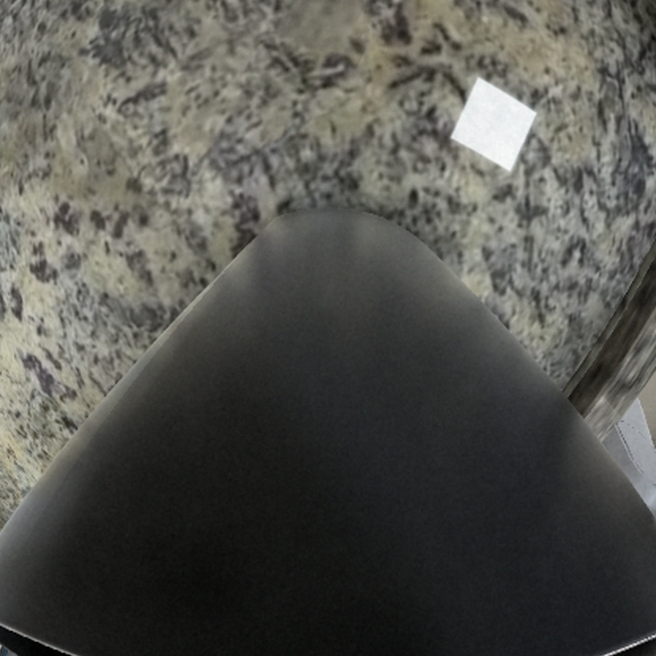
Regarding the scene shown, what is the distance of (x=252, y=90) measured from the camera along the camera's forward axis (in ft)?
0.439

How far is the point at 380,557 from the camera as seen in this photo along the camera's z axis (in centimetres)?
2.1

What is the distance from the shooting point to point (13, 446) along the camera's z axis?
0.240 meters

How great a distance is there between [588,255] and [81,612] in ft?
0.699

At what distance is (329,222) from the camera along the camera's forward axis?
121 mm

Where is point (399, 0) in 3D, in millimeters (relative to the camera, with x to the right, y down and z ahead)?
(29, -133, 114)

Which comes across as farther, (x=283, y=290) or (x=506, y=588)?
(x=283, y=290)

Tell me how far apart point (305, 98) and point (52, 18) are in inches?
5.58

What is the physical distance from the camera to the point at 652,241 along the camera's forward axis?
0.503ft

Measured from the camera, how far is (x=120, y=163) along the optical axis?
0.147m

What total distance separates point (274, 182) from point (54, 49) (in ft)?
0.450

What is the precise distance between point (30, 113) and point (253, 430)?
8.27 inches

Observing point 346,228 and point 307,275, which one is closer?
point 307,275

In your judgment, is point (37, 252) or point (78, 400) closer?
point (37, 252)

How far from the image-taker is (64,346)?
0.192 metres

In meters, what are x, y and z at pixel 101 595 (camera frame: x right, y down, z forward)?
(-0.015, 0.018, 0.018)

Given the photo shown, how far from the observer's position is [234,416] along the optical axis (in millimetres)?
34

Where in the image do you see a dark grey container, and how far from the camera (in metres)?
(324,394), 0.037 metres
